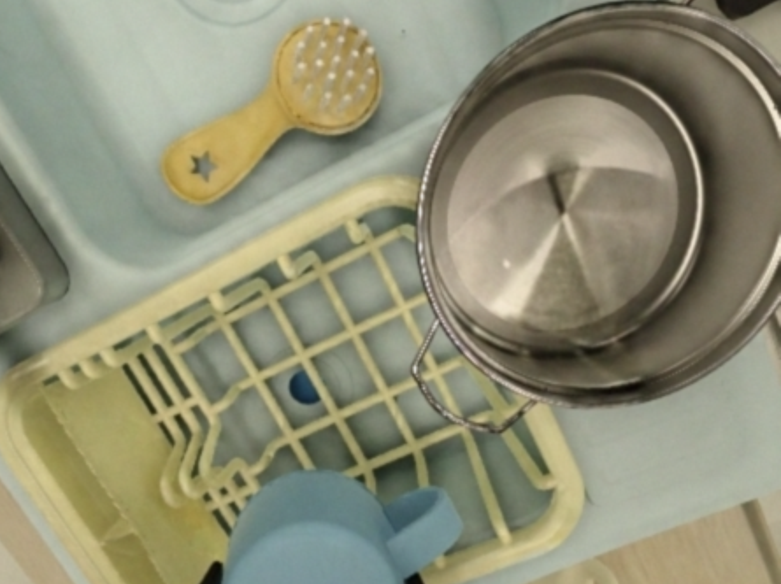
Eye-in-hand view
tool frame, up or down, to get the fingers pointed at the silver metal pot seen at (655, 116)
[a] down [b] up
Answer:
[b]
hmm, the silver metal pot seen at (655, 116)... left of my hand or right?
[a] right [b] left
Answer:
[a]
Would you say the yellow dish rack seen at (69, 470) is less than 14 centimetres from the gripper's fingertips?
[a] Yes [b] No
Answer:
[a]
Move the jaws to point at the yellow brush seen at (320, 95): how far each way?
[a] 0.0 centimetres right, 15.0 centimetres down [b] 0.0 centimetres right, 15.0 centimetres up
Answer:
[b]
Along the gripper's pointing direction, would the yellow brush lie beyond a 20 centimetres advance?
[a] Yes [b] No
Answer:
[b]
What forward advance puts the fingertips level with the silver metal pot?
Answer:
2.2 centimetres.
